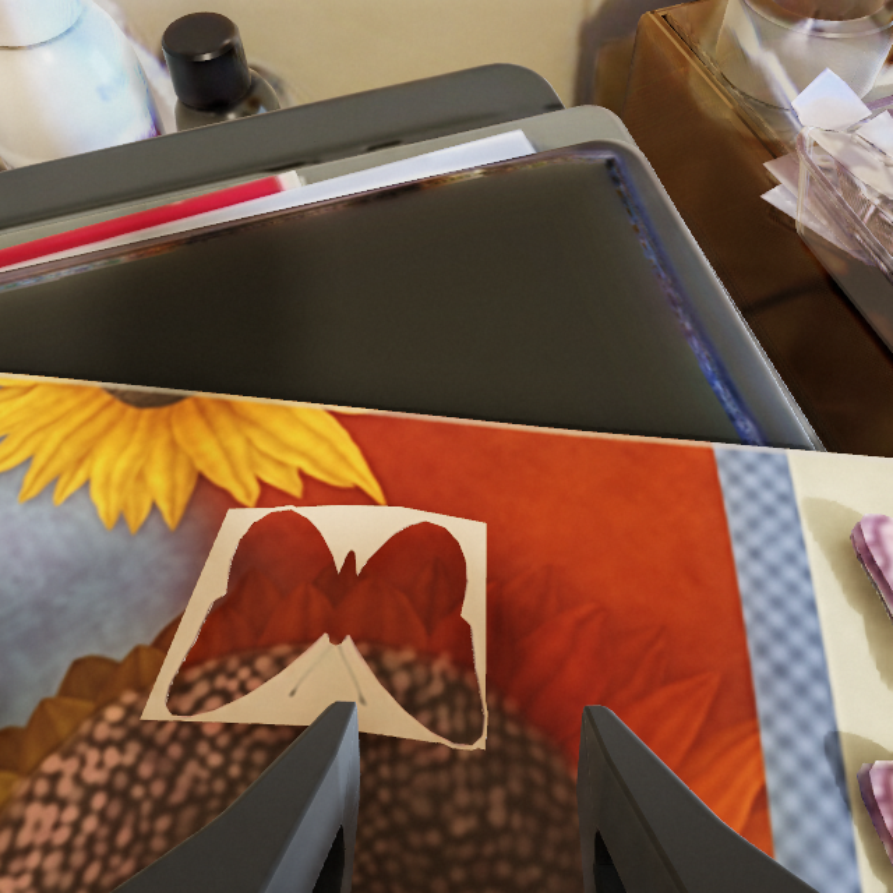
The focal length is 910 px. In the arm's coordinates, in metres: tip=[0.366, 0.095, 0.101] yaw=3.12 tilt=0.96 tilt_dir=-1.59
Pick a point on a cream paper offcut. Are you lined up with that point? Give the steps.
Cream paper offcut: at (290, 705)
Spot straight below the gripper: (465, 808)
Offset right in the image: about -0.031 m
Offset up in the image: about 0.016 m
Image right, in the arm's axes = (cos(yaw), sin(yaw)) = (cos(3.12), sin(3.12)) = (-1.000, 0.022)
Image up, in the arm's axes = (-sin(yaw), cos(yaw)) = (-0.022, -1.000)
Move = offset right * image right + offset up * image up = -0.031 * (-1.000, 0.022) + 0.016 * (-0.022, -1.000) = (0.031, -0.017) m
Goal = tip + move = (0.366, 0.095) + (0.031, -0.017) = (0.397, 0.078) m
Distance to move = sqrt(0.031^2 + (-0.017)^2) = 0.035 m
Lined up (within 0.02 m)? 0.035 >= 0.02, so no
